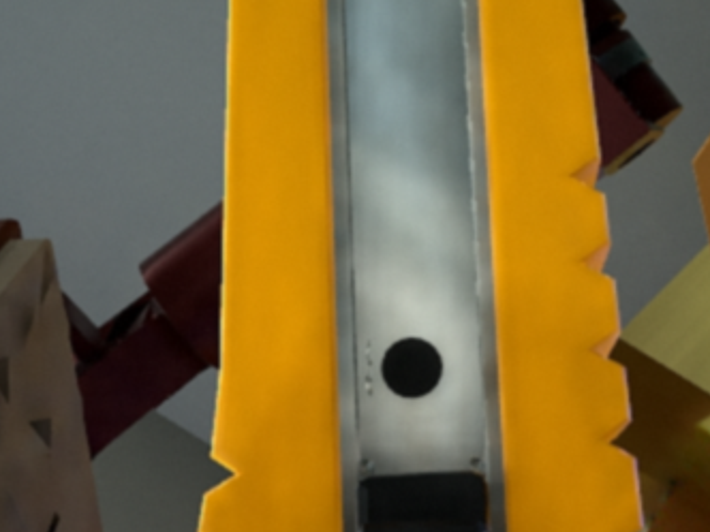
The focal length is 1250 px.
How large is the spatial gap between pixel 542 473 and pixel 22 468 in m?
0.038

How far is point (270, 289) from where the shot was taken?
92mm

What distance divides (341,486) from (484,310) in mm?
17

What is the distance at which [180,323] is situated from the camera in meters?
0.611

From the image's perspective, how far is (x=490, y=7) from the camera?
0.095 metres

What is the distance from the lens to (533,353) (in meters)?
0.088

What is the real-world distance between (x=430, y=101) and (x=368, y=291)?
0.016 m

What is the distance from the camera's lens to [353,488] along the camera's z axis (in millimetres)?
90

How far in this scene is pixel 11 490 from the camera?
6.1 centimetres

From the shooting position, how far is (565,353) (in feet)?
0.289

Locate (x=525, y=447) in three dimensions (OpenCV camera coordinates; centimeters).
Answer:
(1.2, 1.3, 8.7)

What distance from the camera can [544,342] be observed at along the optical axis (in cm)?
8.8

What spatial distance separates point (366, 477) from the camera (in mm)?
87

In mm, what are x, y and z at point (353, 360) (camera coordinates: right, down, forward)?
(0, 7, 92)

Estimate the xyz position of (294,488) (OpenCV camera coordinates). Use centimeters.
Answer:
(-0.4, 1.6, 8.8)

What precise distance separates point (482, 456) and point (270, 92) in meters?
0.031
